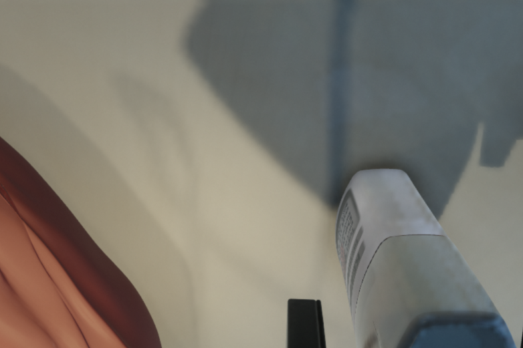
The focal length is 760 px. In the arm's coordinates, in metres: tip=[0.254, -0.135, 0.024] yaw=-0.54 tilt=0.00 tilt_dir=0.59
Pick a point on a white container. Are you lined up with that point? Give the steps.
White container: at (364, 212)
Where the gripper would land: (371, 217)
Error right in the image ≈ -0.008 m
Error up in the image ≈ 0.014 m
Image right, in the arm's axes = (cos(yaw), sin(yaw)) = (cos(-0.54), sin(-0.54)) = (0.858, -0.514)
Image up, in the arm's axes = (-sin(yaw), cos(yaw)) = (0.514, 0.858)
Move = error right × image right + error up × image up = -0.008 × (0.858, -0.514) + 0.014 × (0.514, 0.858) = (0.000, 0.016) m
New position = tip + move = (0.254, -0.135) + (0.000, 0.016) = (0.254, -0.119) m
Length of the move = √(0.000² + 0.016²) = 0.016 m
Lined up (within 0.02 m)? 0.016 < 0.02, so yes
